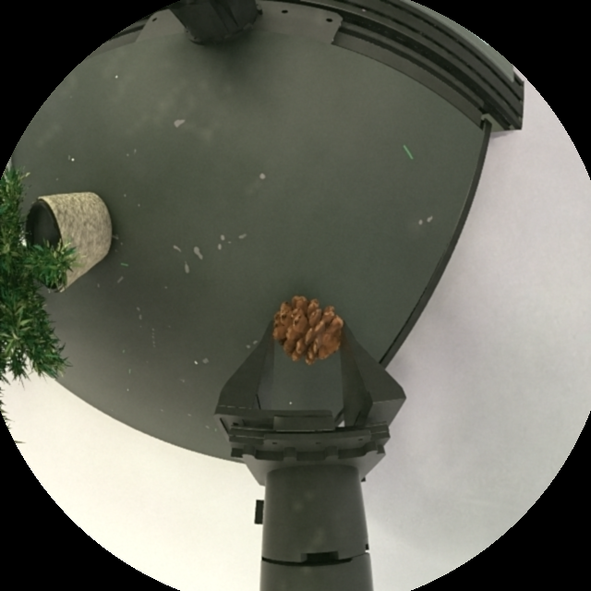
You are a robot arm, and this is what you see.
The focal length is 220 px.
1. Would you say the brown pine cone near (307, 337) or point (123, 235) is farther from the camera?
Point (123, 235).
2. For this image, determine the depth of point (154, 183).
143 mm.
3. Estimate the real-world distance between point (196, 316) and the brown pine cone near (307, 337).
127 mm.
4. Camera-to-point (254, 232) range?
168 mm.
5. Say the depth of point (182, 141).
129 mm.
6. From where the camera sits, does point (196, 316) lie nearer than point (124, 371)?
Yes.
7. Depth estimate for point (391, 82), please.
105 mm.
